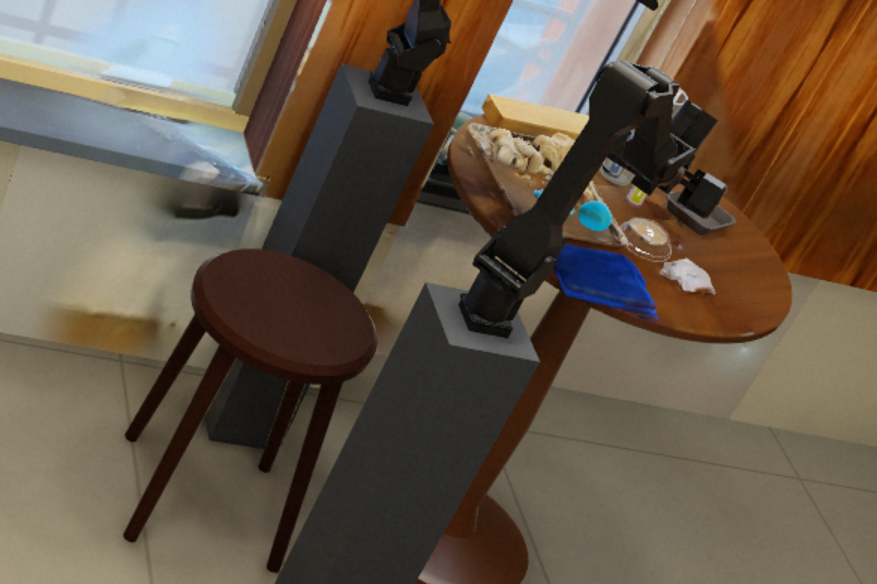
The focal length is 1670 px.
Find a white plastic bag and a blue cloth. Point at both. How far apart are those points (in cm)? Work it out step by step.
White plastic bag: at (685, 271), depth ≈ 264.3 cm
Blue cloth: at (570, 268), depth ≈ 251.0 cm
Offset in the image plane ≈ 20.5 cm
Depth offset = 264.3 - 251.0 = 13.3 cm
Distance = √(offset in the image plane² + depth offset²) = √(20.5² + 13.3²) = 24.4 cm
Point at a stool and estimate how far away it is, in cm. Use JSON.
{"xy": [255, 300], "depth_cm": 272.0}
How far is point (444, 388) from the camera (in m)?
2.296
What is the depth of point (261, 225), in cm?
312.1
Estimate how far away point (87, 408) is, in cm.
307.6
